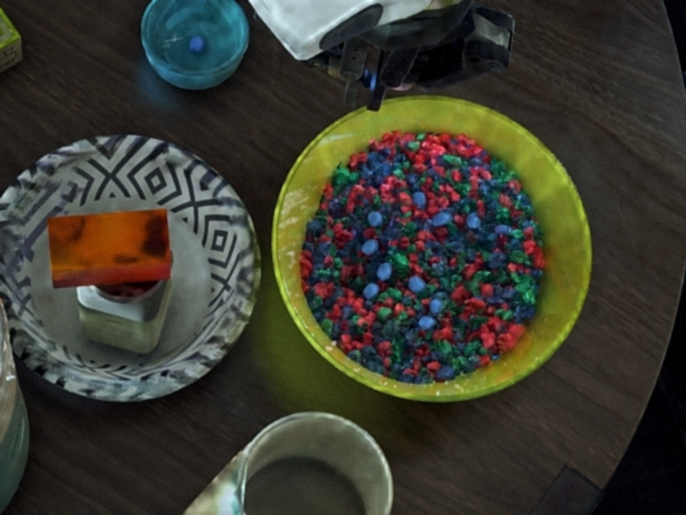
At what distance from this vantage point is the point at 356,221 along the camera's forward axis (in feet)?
3.62

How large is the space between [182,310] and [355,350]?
10.5cm

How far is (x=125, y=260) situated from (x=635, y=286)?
32.8cm

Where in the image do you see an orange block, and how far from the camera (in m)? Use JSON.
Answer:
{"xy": [129, 248], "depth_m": 0.962}

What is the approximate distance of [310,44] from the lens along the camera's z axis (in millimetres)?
831

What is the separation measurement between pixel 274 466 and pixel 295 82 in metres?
0.23

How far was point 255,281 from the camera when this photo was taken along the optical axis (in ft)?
3.51

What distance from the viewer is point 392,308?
1.08m

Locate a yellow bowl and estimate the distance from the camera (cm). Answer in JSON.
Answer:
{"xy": [564, 249], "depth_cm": 108.4}

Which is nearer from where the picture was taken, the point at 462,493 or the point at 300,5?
the point at 300,5

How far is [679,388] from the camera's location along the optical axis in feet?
6.86

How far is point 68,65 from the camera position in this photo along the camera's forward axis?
1.14 m

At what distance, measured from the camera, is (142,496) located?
3.494ft

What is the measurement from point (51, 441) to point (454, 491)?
8.84 inches

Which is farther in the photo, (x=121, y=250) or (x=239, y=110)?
(x=239, y=110)

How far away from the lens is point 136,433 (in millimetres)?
1076

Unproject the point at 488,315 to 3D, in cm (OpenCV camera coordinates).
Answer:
(8.1, 3.2, 109.2)

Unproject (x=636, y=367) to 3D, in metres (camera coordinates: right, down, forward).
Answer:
(0.169, 0.063, 1.119)

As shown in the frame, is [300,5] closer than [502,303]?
Yes
